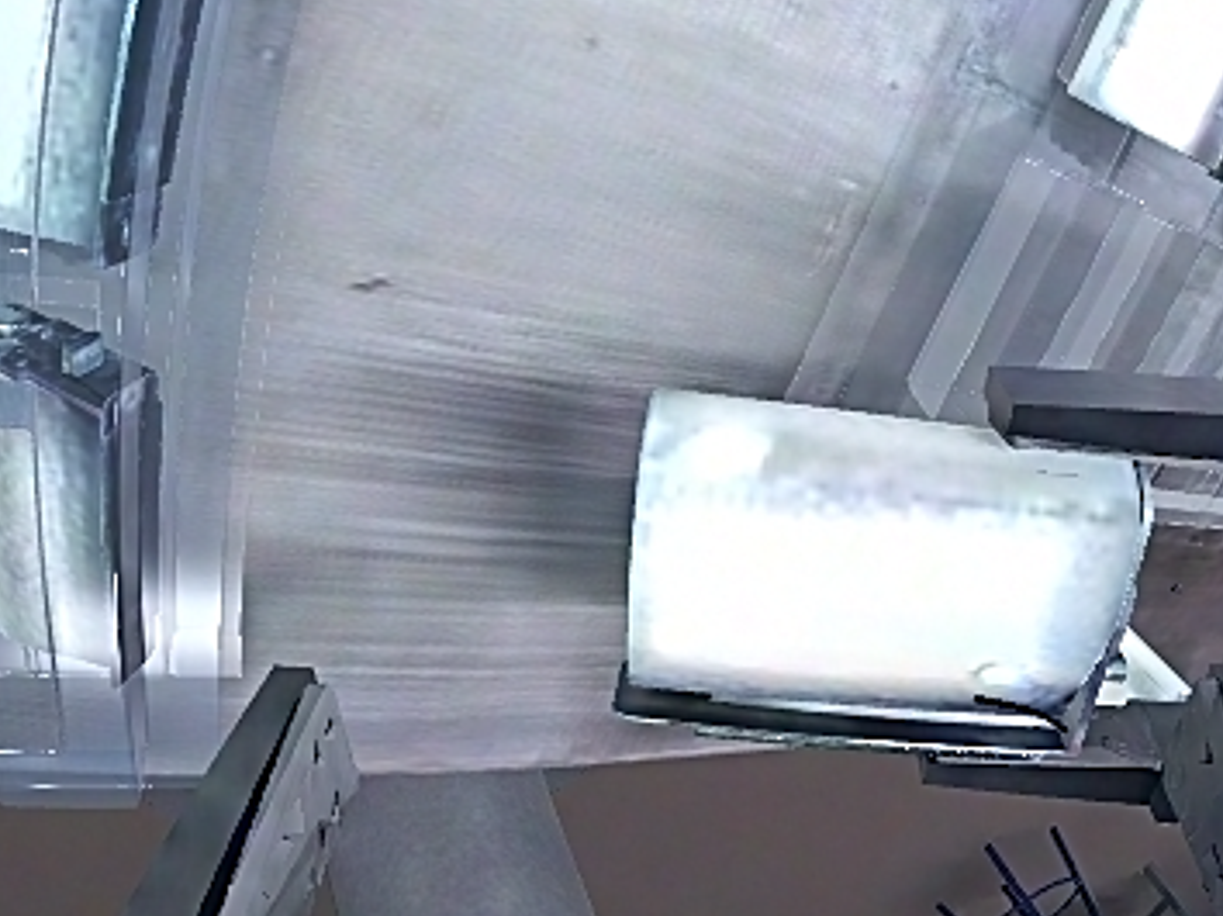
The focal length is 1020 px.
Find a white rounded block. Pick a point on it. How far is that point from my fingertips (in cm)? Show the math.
Where the fingertips would meet: at (766, 748), depth ~ 9.7 cm
White rounded block: at (893, 534), depth ~ 12.9 cm
Forward = object depth - fingertip depth = 12.9 - 9.7 = 3.2 cm
Right of the fingertips ~ 1.7 cm
Down from the fingertips ~ -1.9 cm
Total distance = sqrt(forward**2 + right**2 + down**2) = sqrt(3.2**2 + 1.7**2 + (-1.9)**2) = 4.1 cm
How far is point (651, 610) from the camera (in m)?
0.135
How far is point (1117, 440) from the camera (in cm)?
12.8
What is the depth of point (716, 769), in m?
1.702
